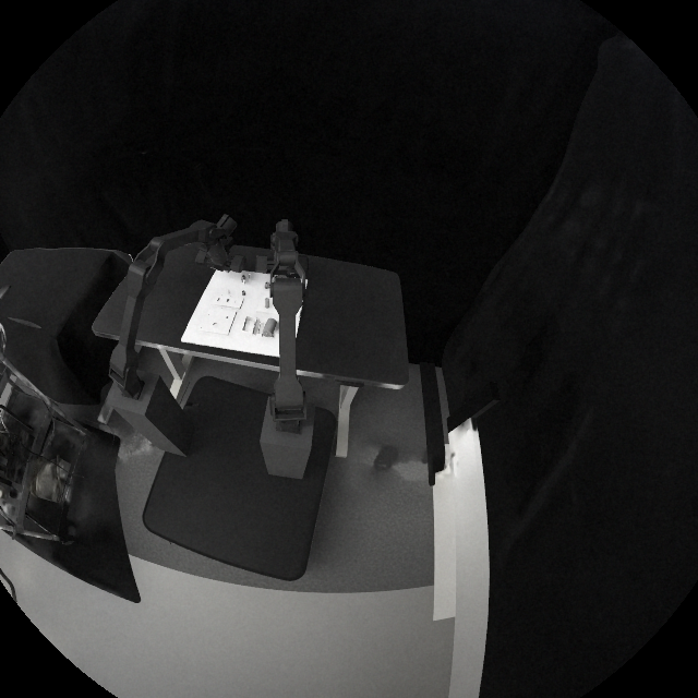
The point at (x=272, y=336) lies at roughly 92.4 cm from the camera.
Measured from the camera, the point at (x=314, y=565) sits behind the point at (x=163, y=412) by 33.7 cm.
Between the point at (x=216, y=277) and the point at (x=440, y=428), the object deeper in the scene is the point at (x=440, y=428).
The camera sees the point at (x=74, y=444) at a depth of 104.2 cm.
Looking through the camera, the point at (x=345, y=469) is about 147.7 cm away.
